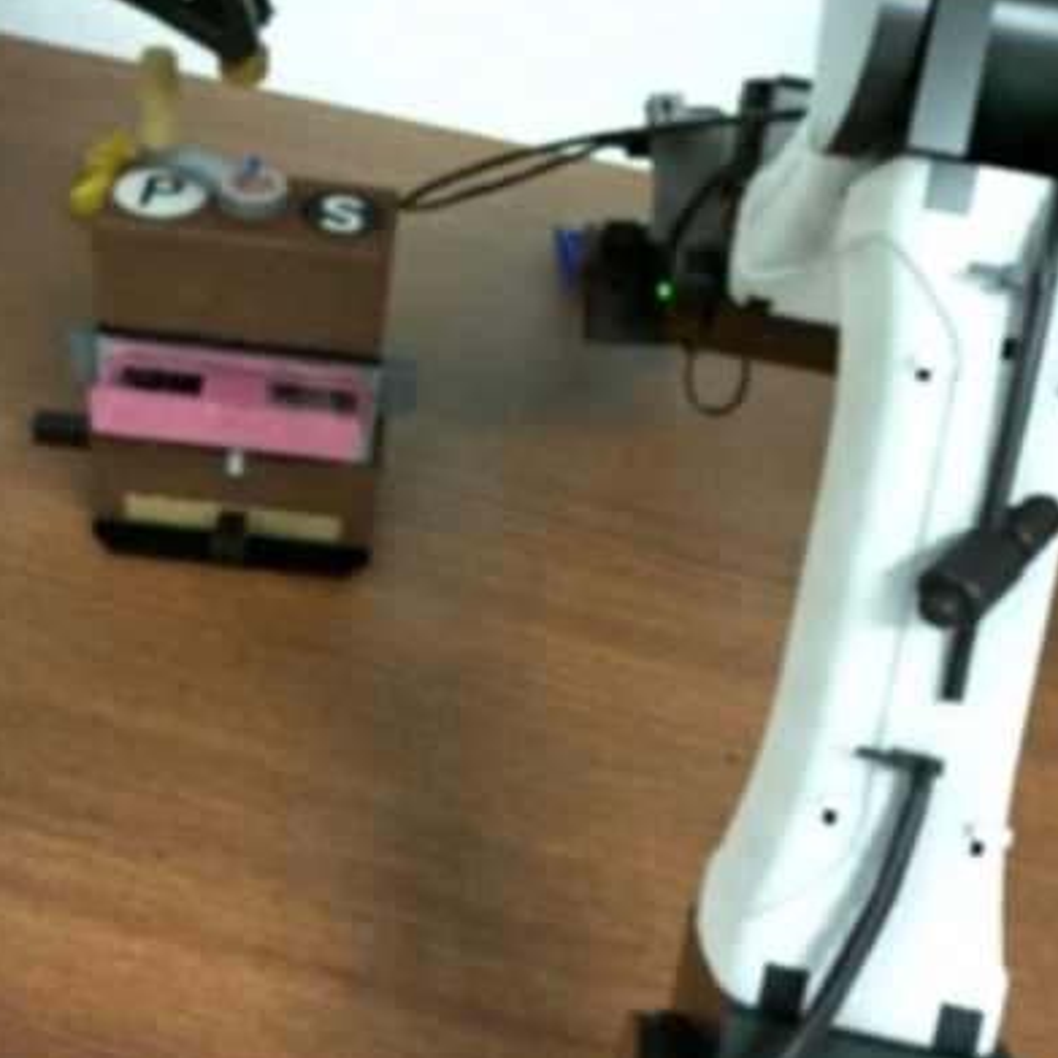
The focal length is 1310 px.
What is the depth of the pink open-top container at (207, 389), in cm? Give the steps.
Real size ≈ 15.9 cm
Edge pixels: (70, 374), (410, 413)
Apparent size = √((410 - 70)² + (413 - 374)²) = 342 px
Depth = focal length × real size / apparent size = 1310 × 15.9 / 342 = 60.9 cm
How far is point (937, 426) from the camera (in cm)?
29.2
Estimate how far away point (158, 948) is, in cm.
48.5
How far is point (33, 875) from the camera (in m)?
0.501
